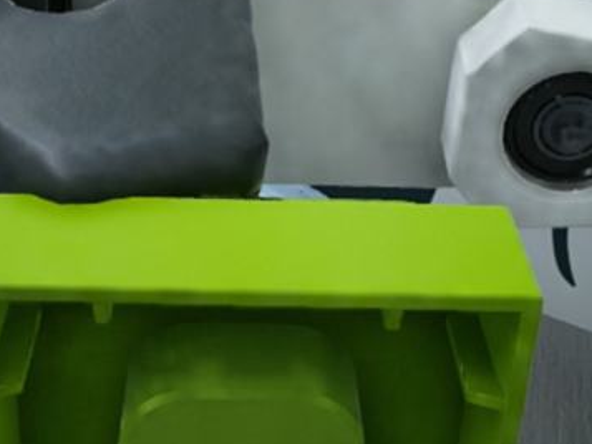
[INFO] viewer distance to pixel (x=123, y=110): 0.07 m
[INFO] closer: pixel (x=524, y=131) or pixel (x=241, y=231): pixel (x=241, y=231)
[INFO] depth order pixel (x=204, y=310) vs pixel (x=536, y=196) - farther: pixel (x=536, y=196)
[INFO] pixel (x=123, y=110) to pixel (x=536, y=196) straight line: 0.11 m
[INFO] pixel (x=65, y=63) distance to camera: 0.08 m
[INFO] pixel (x=524, y=131) ↔ pixel (x=204, y=310) distance: 0.11 m
[INFO] pixel (x=206, y=428) depth from viewpoint: 0.07 m
